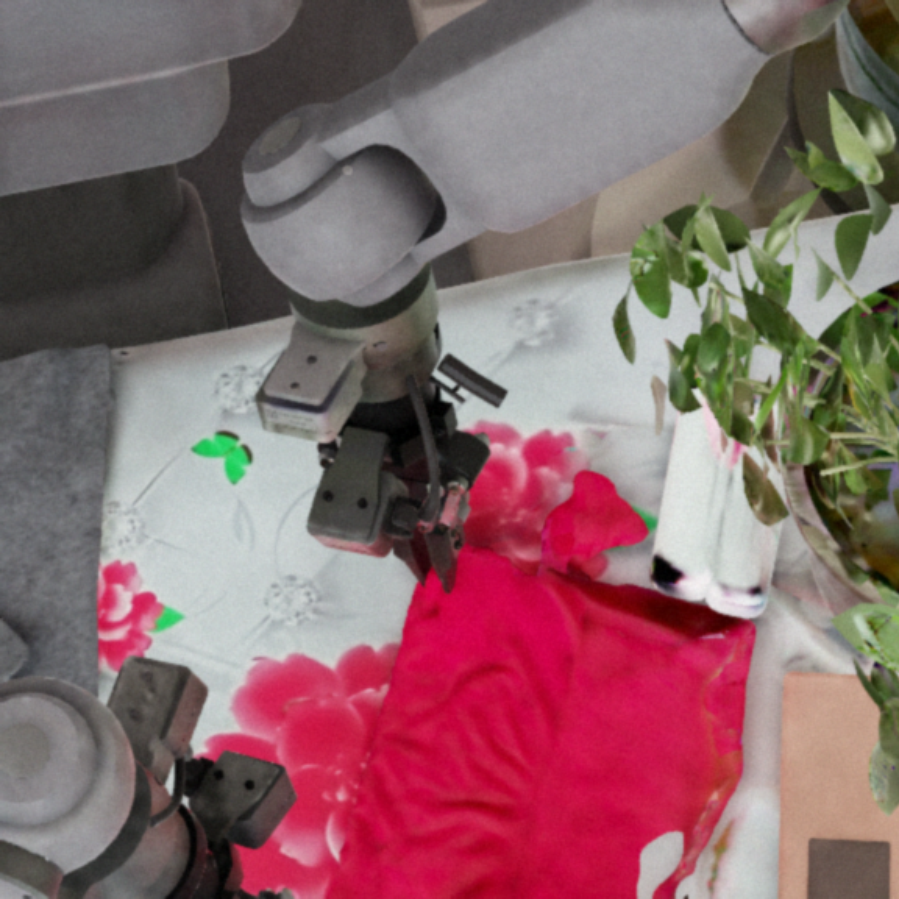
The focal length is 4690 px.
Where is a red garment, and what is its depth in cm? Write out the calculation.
Location: (562, 703)
Edges: (393, 666), (742, 763)
Size in the image = √((742 − 393)² + (763 − 666)²) = 362 px
True size ≈ 20.1 cm
Distance = focal length × true size / size in the image = 4690 × 20.1 / 362 = 260.4 cm
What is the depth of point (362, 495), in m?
2.451
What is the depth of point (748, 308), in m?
2.405
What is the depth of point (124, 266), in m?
3.185
